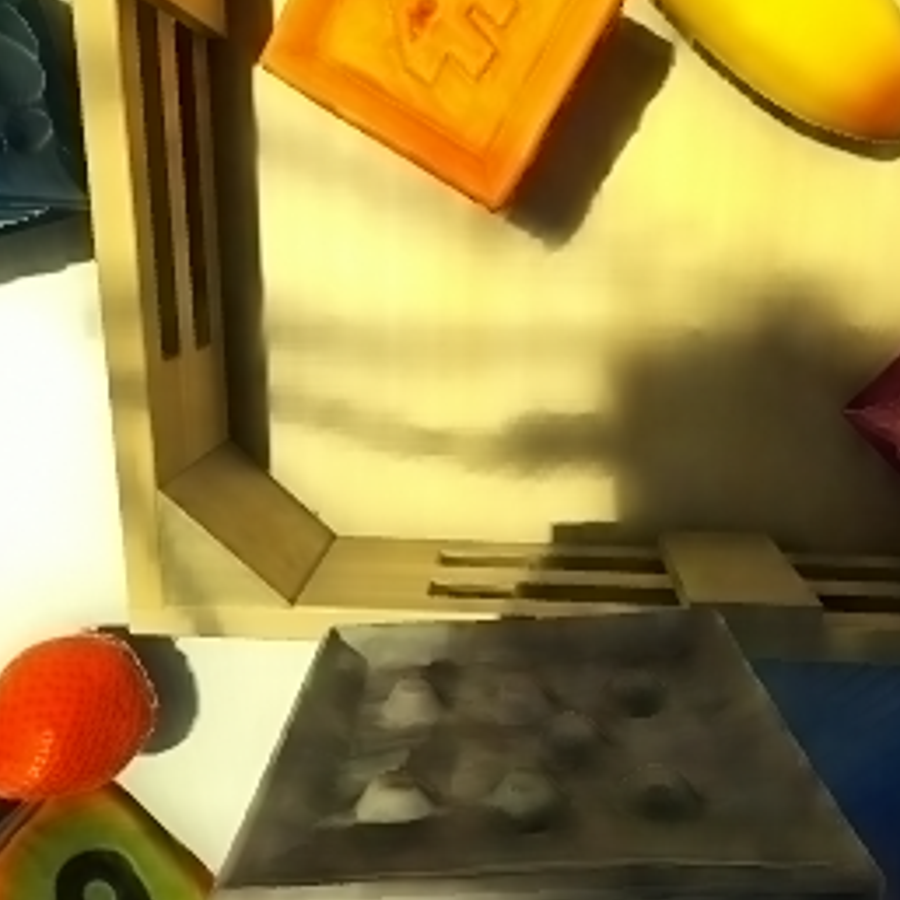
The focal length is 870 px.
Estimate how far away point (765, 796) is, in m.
0.081
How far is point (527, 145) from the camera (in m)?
0.167
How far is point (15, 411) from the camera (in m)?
0.242
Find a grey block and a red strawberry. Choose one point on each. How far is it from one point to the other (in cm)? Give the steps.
Grey block: at (684, 894), depth ≈ 6.8 cm
Red strawberry: at (22, 730), depth ≈ 22.0 cm
Gap in the image plane ≈ 13.8 cm
Depth gap = 22.0 − 6.8 = 15.2 cm
Total distance = √(gap in the image plane² + depth gap²) = √(13.8² + 15.2²) = 20.5 cm
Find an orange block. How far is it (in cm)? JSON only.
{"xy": [481, 43], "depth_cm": 16.5}
